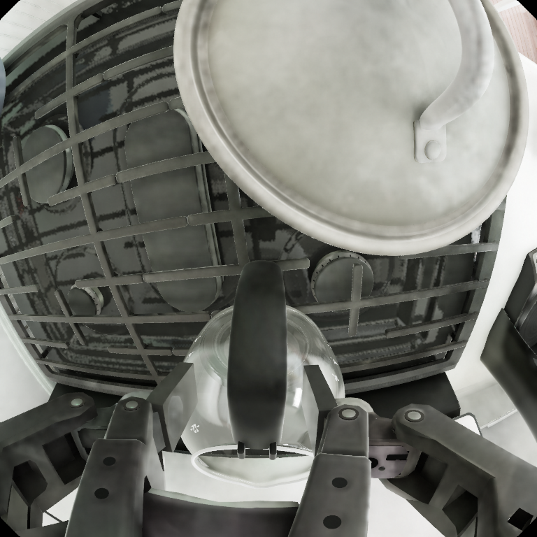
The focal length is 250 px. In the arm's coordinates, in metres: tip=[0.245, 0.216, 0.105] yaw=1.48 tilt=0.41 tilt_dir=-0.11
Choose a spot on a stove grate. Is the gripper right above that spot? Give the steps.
Stove grate: at (489, 259)
Going straight down, the gripper lands at: (251, 352)
Offset right in the picture ≈ 0.275 m
Offset up in the picture ≈ 0.007 m
Picture right, in the arm's axes = (cos(yaw), sin(yaw)) = (cos(1.48), sin(1.48)) = (0.091, 0.996)
Picture up, in the arm's axes = (-sin(yaw), cos(yaw)) = (-0.996, 0.091)
Move = offset right * picture right + offset up * picture up = 0.275 * (0.091, 0.996) + 0.007 * (-0.996, 0.091) = (0.018, 0.275) m
Target = tip + move = (0.245, 0.216) + (0.018, 0.275) = (0.263, 0.491) m
Distance to move = sqrt(0.018^2 + 0.275^2) = 0.276 m
Lined up (within 0.02 m)? 0.276 >= 0.02, so no
